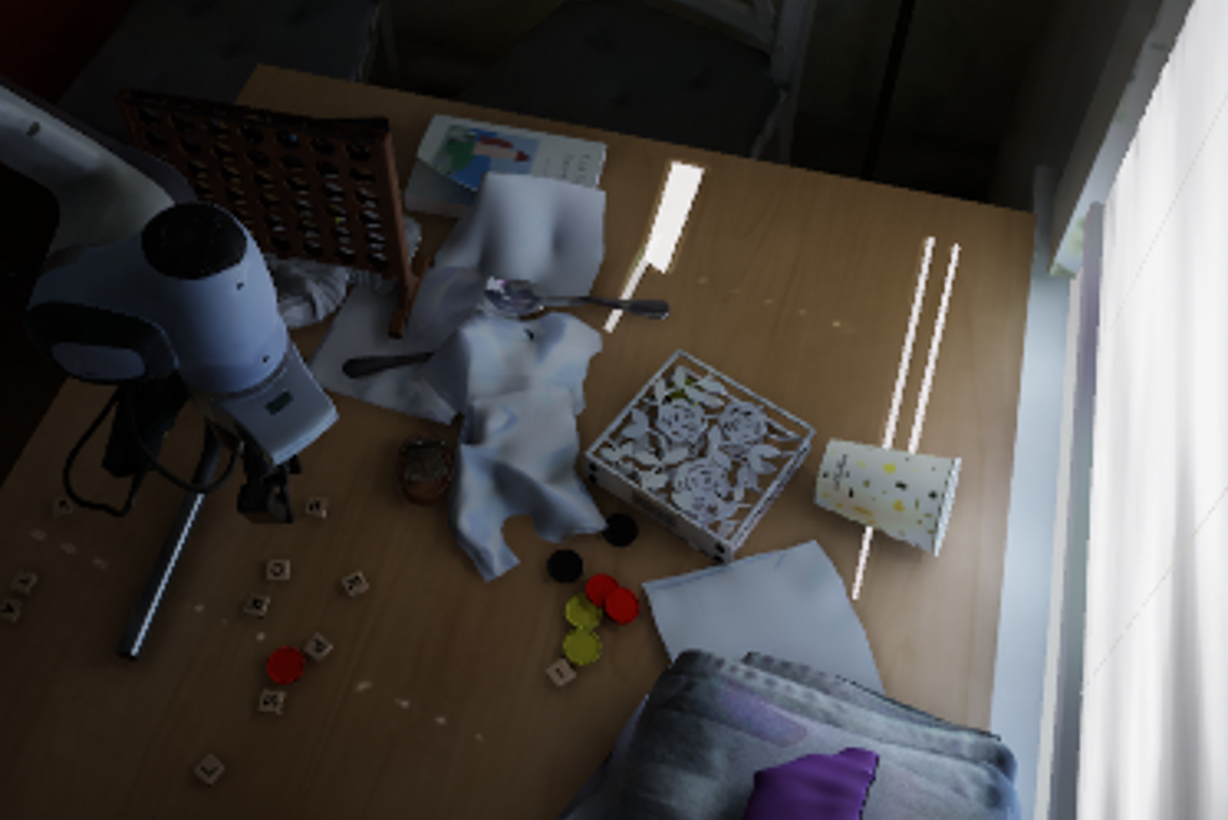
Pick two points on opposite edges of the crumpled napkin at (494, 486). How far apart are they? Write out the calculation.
True size: about 11.8 cm
Endpoints: (448, 499), (572, 466)
Size in the image = sqrt((572 - 448)^2 + (499 - 466)^2) = 128 px
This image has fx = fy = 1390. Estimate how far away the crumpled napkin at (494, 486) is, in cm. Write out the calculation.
Depth = focal length * true size / size in the image = 1390 * 11.8 / 128 = 128.1 cm
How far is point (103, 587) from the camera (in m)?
1.232
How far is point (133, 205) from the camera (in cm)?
103.1
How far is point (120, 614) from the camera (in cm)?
121.5
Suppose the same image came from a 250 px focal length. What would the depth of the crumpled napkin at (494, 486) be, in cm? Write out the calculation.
Depth = focal length * true size / size in the image = 250 * 11.8 / 128 = 23.0 cm
